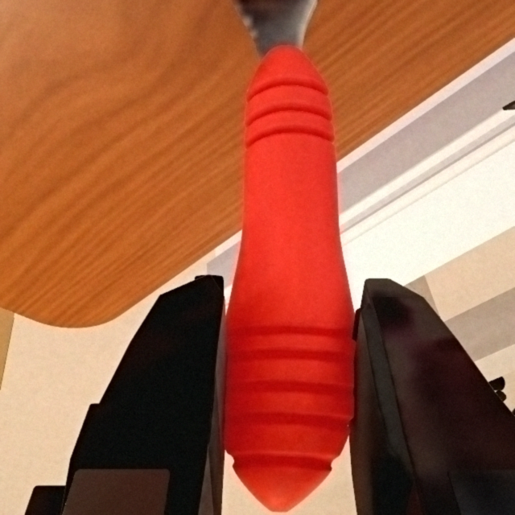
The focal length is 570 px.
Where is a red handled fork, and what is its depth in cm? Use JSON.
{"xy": [311, 312], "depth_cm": 9.4}
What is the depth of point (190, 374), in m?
0.073
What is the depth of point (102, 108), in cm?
21.0
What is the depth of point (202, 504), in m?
0.060
